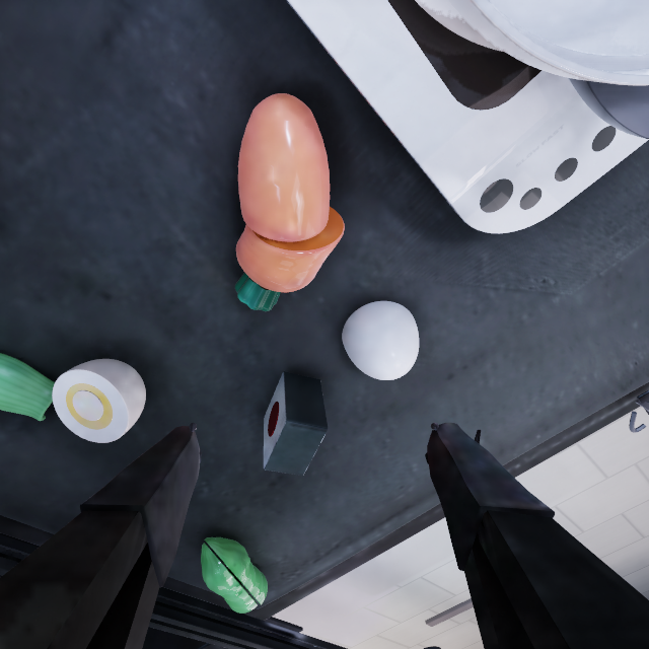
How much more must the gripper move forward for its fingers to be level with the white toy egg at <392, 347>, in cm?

Approx. 7.3 centimetres.

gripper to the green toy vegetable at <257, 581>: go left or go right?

Left.

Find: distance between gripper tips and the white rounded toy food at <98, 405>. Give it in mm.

Approx. 126 millimetres.

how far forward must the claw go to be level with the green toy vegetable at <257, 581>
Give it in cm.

Approx. 4.2 centimetres.

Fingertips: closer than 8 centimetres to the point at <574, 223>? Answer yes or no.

No.

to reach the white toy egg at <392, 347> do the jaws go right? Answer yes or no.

Yes.

